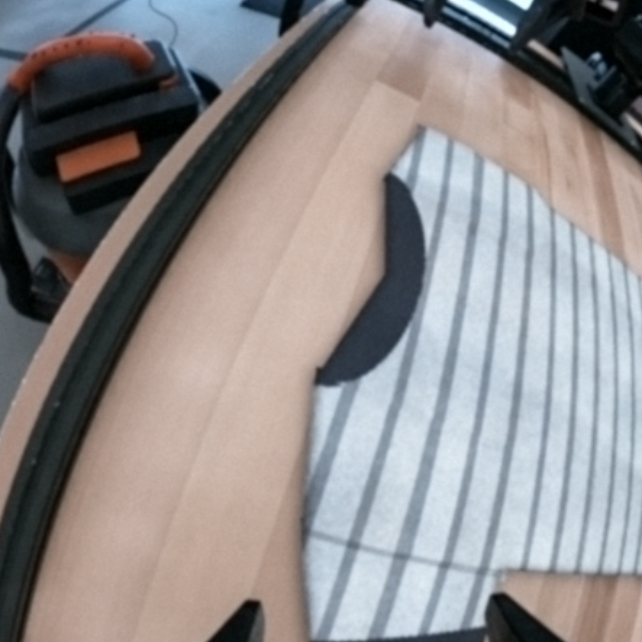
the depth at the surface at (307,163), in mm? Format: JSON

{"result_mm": 260}

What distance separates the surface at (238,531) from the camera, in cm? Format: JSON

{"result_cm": 16.9}

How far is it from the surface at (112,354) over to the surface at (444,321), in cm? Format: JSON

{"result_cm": 18.1}

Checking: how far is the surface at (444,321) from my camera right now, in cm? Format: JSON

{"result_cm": 23.6}

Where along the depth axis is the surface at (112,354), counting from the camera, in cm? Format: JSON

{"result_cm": 16.8}

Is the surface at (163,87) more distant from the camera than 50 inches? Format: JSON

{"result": false}

